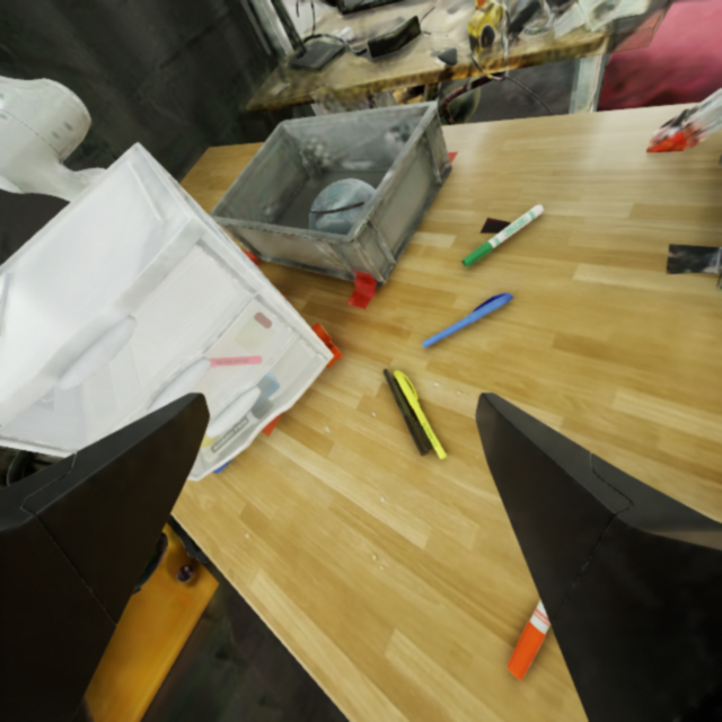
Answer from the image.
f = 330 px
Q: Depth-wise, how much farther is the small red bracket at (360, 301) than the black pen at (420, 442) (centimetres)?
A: The small red bracket at (360, 301) sits 16.0 cm further back.
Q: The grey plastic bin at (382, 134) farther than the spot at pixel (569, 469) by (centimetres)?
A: 55.8 cm farther.
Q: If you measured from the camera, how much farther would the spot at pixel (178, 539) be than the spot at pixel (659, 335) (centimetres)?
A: Looks like 105.5 cm.
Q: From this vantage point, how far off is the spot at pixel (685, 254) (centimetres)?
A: I'd estimate 39.6 cm.
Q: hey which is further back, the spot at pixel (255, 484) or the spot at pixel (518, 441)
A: The farther one is the spot at pixel (255, 484).
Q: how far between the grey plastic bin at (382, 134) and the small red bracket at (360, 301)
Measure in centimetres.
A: Roughly 33.2 cm.
